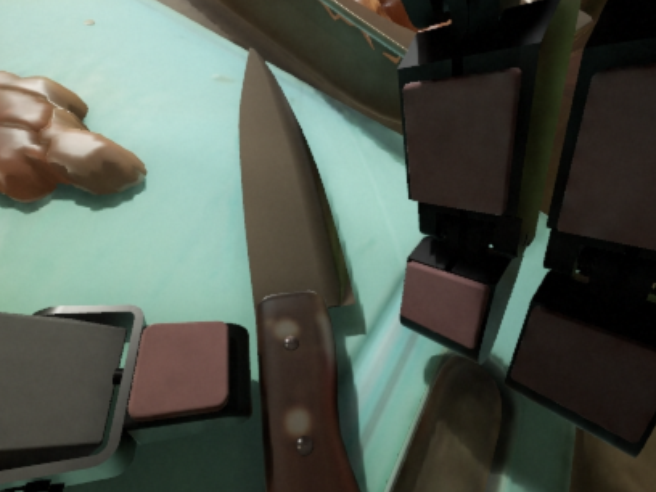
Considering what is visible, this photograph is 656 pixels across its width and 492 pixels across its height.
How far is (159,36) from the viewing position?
20.0 cm

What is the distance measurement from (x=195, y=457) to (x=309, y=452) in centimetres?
3.5

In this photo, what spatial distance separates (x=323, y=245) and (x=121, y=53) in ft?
0.594

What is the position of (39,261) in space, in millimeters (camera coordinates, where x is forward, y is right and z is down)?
(106, -105, 6)

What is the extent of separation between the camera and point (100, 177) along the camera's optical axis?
0.397 ft

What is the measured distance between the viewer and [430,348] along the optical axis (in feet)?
0.378

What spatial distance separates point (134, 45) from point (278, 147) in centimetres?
13.3

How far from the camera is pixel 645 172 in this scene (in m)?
0.048

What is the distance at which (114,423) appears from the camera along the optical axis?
6.1 centimetres

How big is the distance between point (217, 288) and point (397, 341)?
0.072m

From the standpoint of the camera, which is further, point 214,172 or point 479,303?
point 214,172

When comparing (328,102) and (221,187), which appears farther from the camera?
(328,102)

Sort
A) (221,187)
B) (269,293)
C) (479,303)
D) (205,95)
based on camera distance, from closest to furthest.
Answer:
(479,303), (269,293), (221,187), (205,95)

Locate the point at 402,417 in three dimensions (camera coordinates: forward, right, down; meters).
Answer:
(0.100, 0.025, 0.058)

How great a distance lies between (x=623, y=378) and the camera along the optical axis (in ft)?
0.196

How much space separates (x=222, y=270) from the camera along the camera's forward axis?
0.117m

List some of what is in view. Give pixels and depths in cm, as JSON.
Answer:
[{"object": "brown handled knife", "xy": [291, 348], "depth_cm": 9.0}]

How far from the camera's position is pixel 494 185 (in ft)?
0.213
